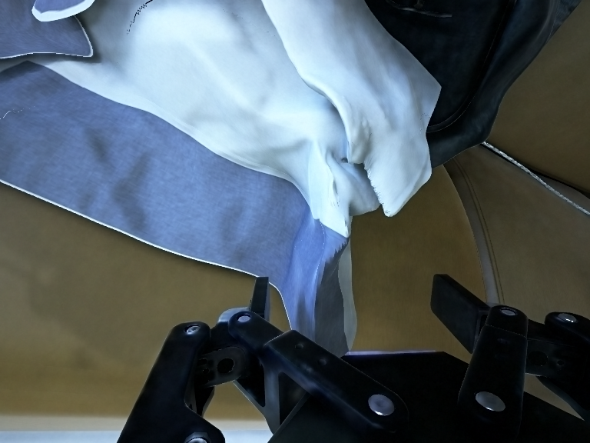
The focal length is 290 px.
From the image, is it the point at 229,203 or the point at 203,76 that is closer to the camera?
the point at 203,76

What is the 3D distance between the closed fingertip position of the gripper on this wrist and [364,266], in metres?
0.11

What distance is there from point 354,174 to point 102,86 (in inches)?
7.57

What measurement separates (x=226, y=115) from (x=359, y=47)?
0.288 feet

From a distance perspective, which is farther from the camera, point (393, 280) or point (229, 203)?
point (393, 280)

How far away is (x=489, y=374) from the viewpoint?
73 millimetres

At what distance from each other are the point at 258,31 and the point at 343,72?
6.7 centimetres

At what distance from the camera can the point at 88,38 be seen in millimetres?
206

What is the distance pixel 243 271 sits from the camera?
8.59 inches

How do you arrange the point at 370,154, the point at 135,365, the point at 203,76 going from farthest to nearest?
the point at 135,365 > the point at 203,76 > the point at 370,154

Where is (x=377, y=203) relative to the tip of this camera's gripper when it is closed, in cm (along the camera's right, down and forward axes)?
(1.9, -4.5, 0.1)

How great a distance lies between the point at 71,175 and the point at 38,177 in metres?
0.02

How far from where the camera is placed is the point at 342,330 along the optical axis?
0.17 m

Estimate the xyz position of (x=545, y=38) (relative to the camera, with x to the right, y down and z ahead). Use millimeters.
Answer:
(223, -162, 256)

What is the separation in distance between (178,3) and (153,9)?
0.02 metres

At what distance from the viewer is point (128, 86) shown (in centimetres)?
20.6

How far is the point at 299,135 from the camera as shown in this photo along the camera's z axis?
172 millimetres

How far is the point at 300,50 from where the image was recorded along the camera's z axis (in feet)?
0.46

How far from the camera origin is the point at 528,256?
0.40m

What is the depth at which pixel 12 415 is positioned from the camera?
181mm

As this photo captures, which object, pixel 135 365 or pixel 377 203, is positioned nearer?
pixel 377 203

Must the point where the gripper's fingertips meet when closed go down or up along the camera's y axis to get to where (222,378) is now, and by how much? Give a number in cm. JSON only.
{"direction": "down", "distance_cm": 2.1}

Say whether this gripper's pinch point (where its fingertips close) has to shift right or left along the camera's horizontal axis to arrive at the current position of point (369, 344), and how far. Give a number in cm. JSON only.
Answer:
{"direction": "right", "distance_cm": 3.6}

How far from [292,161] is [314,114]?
36 millimetres

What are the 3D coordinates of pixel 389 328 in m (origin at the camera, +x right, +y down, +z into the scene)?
(0.087, 0.098, 0.266)

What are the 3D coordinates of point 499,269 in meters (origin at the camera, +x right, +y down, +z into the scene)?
(0.266, 0.062, 0.375)

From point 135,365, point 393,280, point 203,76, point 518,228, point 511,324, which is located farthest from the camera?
point 518,228
